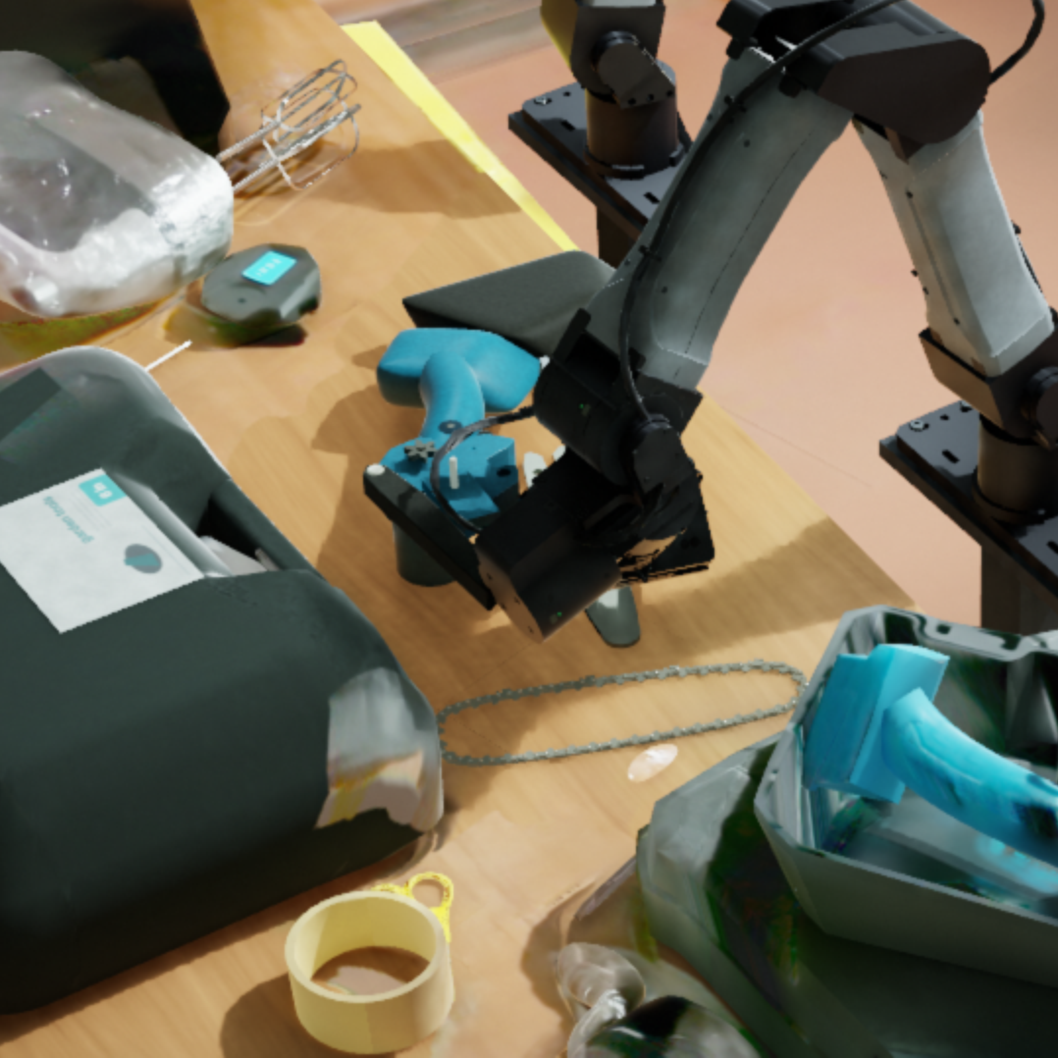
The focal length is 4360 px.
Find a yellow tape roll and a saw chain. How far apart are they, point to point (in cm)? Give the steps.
Yellow tape roll: at (371, 921), depth ≈ 237.8 cm
Saw chain: at (458, 760), depth ≈ 250.5 cm
Offset in the image plane ≈ 9.0 cm
Depth offset = 250.5 - 237.8 = 12.7 cm
Distance = √(offset in the image plane² + depth offset²) = √(9.0² + 12.7²) = 15.6 cm
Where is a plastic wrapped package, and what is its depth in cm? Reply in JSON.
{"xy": [52, 165], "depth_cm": 284.5}
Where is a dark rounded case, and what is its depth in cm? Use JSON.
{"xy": [69, 623], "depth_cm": 239.3}
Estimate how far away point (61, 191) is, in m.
2.832
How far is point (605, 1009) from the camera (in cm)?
231.0
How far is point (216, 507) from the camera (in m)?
2.573
